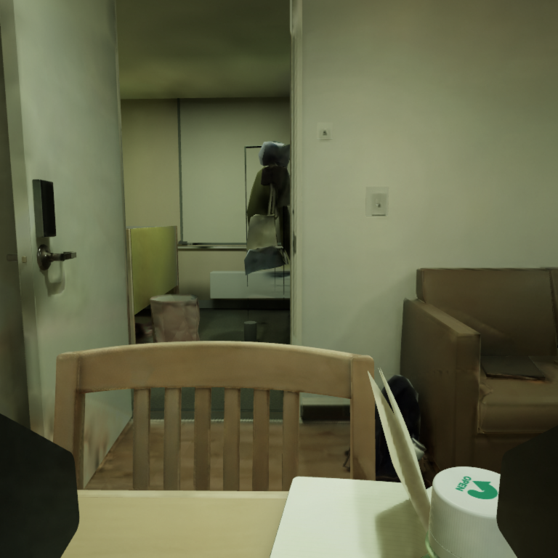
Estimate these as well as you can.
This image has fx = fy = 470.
Prompt: Estimate the distance between the camera and the spot at pixel (17, 220). Give it in m. Number only.
Response: 1.44

Prompt: Find the depth of the spot at pixel (487, 462). Give it in m. Number only.
Response: 1.74

Prompt: Distance of the spot at pixel (402, 506) from the lens, in m? Number only.
Response: 0.46

Prompt: What's the distance from my viewpoint to the spot at pixel (496, 439), in m? Number only.
Response: 1.73

Prompt: Depth of the spot at pixel (415, 448) from the viewer, in m? Number only.
Response: 1.80

Prompt: camera to the spot at pixel (37, 47) distance pls
Give it in m. Number only.
Response: 1.50

Prompt: Guess how far the spot at pixel (465, 373) is from the lens. Give it in m. Number only.
Response: 1.70

